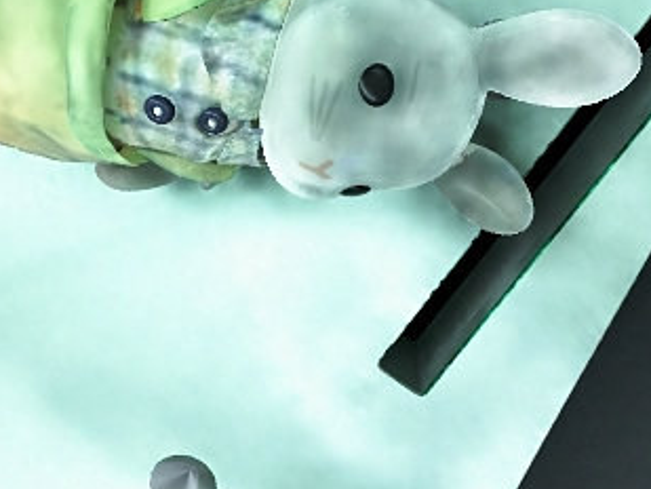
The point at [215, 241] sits 9.9 cm from the camera.
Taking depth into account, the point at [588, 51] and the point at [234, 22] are 4.3 cm apart.
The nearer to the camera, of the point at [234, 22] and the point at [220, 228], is the point at [234, 22].
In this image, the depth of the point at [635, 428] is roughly 13.4 cm.
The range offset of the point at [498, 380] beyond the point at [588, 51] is 4.2 cm.
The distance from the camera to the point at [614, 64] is 6.0 cm.
